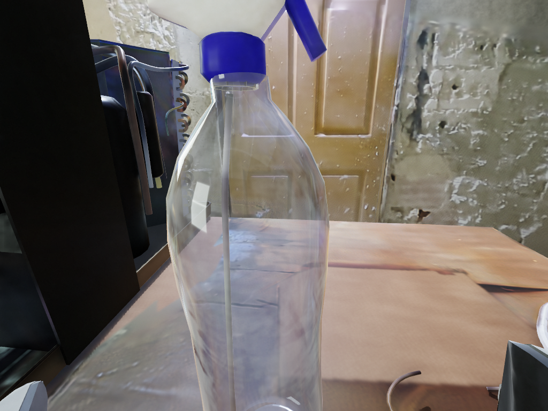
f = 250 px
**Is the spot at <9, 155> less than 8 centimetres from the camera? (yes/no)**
no

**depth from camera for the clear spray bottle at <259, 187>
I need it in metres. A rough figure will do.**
0.09 metres from the camera.

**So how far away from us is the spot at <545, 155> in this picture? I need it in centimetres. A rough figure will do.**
About 124 centimetres from the camera.

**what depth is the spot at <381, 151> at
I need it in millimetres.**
1295 millimetres, roughly.

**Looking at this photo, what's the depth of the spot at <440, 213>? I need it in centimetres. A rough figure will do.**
Estimated at 138 centimetres.

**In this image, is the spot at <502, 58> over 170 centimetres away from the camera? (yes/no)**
no

